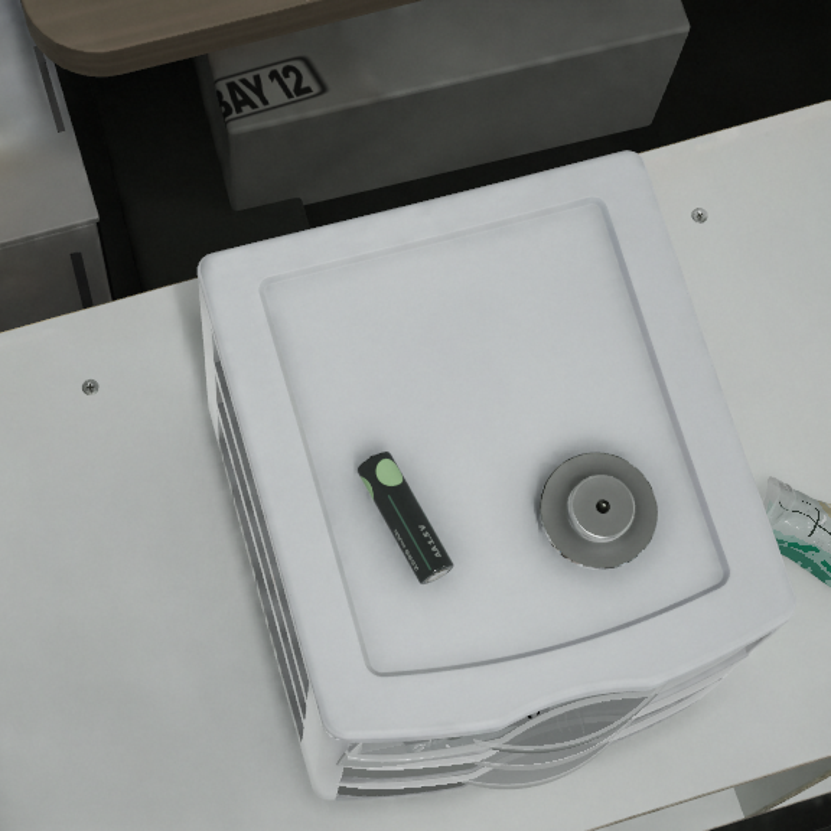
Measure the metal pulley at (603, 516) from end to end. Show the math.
Physical span ≈ 4.3 cm
Opposite edges: (556, 468), (640, 553)
Span in the image = √((640 - 556)² + (553 - 468)²) = 120 px
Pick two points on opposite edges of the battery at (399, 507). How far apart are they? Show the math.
Physical span ≈ 5.1 cm
Opposite edges: (370, 456), (439, 578)
Span in the image = √((439 - 370)² + (578 - 456)²) = 140 px
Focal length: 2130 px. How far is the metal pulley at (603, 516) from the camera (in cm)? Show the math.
Depth = focal length × physical span / span in the image = 2130 × 4.3 / 120 = 76.3 cm
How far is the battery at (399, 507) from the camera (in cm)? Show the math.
Depth = focal length × physical span / span in the image = 2130 × 5.1 / 140 = 77.6 cm
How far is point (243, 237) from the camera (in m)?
1.83
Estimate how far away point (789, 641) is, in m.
0.95
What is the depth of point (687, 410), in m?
0.80
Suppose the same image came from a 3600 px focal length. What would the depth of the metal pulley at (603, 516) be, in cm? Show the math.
Depth = focal length × physical span / span in the image = 3600 × 4.3 / 120 = 129.0 cm
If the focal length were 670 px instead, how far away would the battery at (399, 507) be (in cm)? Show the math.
Depth = focal length × physical span / span in the image = 670 × 5.1 / 140 = 24.4 cm
